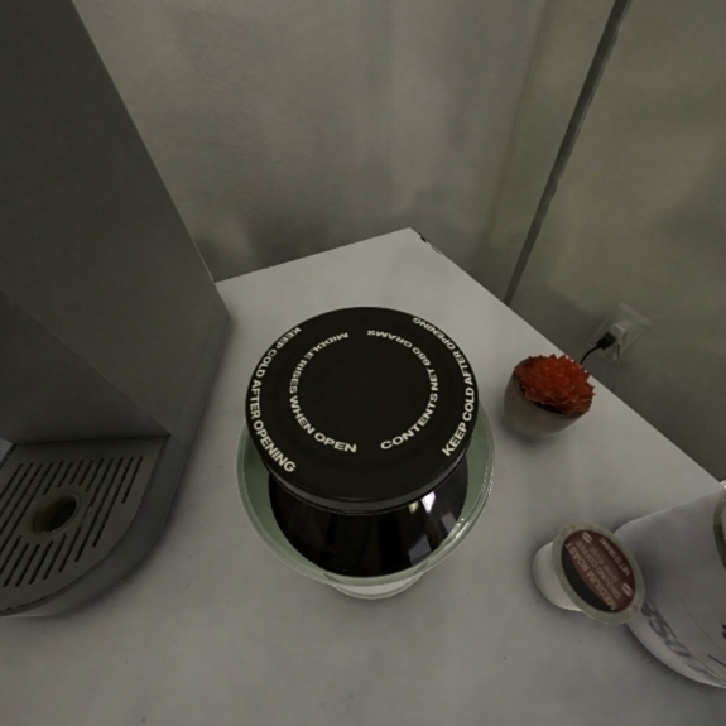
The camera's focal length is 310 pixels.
Pixel <667, 92> is how far from the camera?
Answer:
The z-distance from the camera to pixel <667, 92> is 429 mm.
Is the potted red succulent located at <538, 380> nearer to the camera than the coffee pod located at <597, 559>, or the other way round?
Answer:
Of the two, the coffee pod located at <597, 559> and the potted red succulent located at <538, 380>, the one nearest the camera is the coffee pod.
Does the thin gray pole located at <615, 18> sit beyond the 100 mm mark from the camera? Write 1 for yes and 0 for no.
Answer:
1
